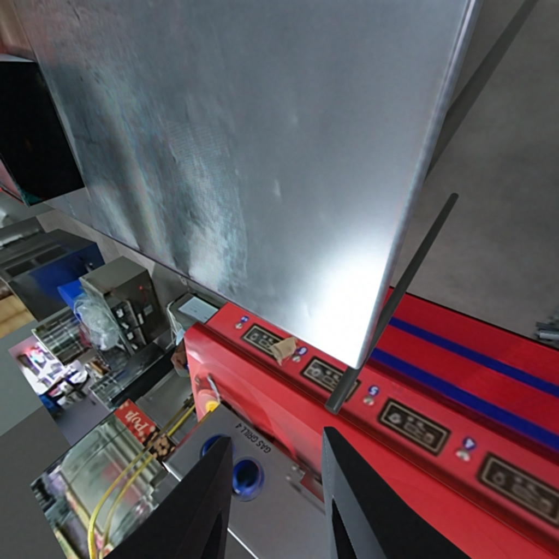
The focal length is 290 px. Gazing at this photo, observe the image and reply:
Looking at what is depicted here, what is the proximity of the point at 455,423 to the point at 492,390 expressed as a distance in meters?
0.160

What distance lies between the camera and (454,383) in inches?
28.03

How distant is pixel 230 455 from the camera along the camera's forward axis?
72 millimetres

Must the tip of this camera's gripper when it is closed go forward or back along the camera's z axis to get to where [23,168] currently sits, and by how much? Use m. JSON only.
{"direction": "forward", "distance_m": 0.343}

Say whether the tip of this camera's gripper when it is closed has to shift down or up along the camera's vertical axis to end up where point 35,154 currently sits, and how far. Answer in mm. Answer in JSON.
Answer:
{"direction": "up", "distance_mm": 231}

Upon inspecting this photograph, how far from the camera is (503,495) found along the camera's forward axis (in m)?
0.529

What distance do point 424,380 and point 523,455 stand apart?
216 mm

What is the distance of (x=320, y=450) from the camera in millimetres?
605

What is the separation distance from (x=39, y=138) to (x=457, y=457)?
3.033ft

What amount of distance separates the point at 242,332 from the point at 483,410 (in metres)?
0.623

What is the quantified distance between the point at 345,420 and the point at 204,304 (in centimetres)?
117.5

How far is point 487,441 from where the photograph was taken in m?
0.596

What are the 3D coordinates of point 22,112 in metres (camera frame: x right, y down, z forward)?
(-0.353, -0.229, 0.392)

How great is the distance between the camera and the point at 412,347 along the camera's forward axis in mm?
797

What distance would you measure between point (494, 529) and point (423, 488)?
0.109 meters

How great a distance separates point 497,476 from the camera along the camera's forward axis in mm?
552

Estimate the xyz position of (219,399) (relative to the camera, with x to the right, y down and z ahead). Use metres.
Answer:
(-0.151, 0.301, 0.713)

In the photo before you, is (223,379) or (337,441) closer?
(337,441)

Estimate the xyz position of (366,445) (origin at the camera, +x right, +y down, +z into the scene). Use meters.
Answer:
(0.172, 0.327, 0.564)

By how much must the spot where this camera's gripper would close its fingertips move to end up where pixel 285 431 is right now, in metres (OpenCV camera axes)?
(0.015, 0.306, 0.586)

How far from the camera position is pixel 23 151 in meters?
0.411

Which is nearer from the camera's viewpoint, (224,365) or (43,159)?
(43,159)

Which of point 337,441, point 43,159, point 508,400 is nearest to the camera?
point 337,441

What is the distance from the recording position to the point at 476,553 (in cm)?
42.4

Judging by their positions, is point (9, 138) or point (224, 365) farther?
point (224, 365)

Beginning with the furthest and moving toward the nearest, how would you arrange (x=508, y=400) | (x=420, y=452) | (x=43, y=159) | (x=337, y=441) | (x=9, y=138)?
1. (x=508, y=400)
2. (x=420, y=452)
3. (x=43, y=159)
4. (x=9, y=138)
5. (x=337, y=441)

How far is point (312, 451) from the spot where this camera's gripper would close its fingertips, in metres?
0.646
